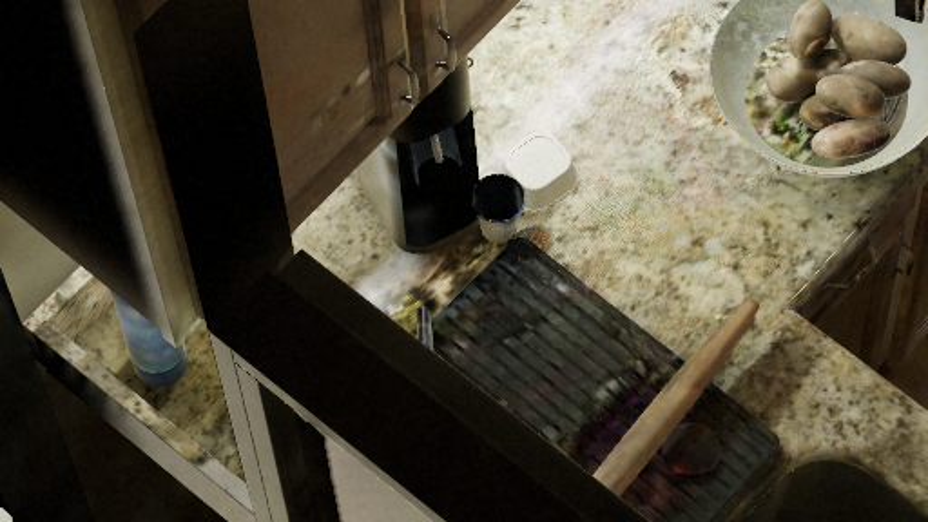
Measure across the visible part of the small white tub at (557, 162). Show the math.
Real span ≈ 8.5 cm
Opposite edges: (519, 143), (559, 199)
Span in the image = sqrt((559 - 519)^2 + (199 - 143)^2) = 69 px
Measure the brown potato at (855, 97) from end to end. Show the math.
Real span ≈ 8.7 cm
Opposite edges: (816, 85), (884, 107)
Span in the image = sqrt((884 - 816)^2 + (107 - 85)^2) = 71 px
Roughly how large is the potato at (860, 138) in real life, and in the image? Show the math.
Real span ≈ 9.2 cm
Opposite edges: (814, 138), (889, 138)
Span in the image = 889 - 814 = 75 px
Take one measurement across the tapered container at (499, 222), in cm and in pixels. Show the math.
Real span ≈ 6.1 cm
Opposite edges: (473, 208), (523, 208)
Span in the image = 523 - 473 = 50 px
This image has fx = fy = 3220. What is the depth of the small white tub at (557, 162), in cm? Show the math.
Depth = focal length * real span / span in the image = 3220 * 8.5 / 69 = 396.7 cm
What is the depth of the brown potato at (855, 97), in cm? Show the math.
Depth = focal length * real span / span in the image = 3220 * 8.7 / 71 = 394.6 cm
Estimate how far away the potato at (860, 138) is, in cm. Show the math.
Depth = focal length * real span / span in the image = 3220 * 9.2 / 75 = 395.0 cm
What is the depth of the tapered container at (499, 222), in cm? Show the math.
Depth = focal length * real span / span in the image = 3220 * 6.1 / 50 = 392.8 cm
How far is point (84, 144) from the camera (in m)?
3.091
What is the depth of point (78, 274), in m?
3.850
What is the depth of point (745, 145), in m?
4.011
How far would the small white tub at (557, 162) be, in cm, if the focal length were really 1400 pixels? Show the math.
Depth = focal length * real span / span in the image = 1400 * 8.5 / 69 = 172.5 cm
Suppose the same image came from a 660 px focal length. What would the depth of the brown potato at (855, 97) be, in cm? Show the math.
Depth = focal length * real span / span in the image = 660 * 8.7 / 71 = 80.9 cm
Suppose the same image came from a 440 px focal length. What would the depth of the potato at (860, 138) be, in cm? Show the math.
Depth = focal length * real span / span in the image = 440 * 9.2 / 75 = 54.0 cm
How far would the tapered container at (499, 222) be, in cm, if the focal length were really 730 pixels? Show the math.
Depth = focal length * real span / span in the image = 730 * 6.1 / 50 = 89.1 cm
